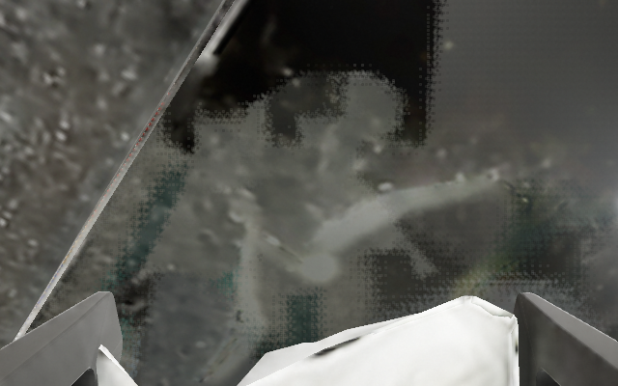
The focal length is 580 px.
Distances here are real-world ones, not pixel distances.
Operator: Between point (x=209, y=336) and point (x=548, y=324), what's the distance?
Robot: Roughly 11.0 centimetres.
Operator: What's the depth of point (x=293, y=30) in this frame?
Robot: 13.4 centimetres.
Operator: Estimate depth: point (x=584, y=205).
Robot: 16.0 centimetres.
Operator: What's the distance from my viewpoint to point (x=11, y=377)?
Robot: Depth: 7.6 centimetres.
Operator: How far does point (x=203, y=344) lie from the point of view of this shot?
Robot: Looks like 18.0 centimetres.
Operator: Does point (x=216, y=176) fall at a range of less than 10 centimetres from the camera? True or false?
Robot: false
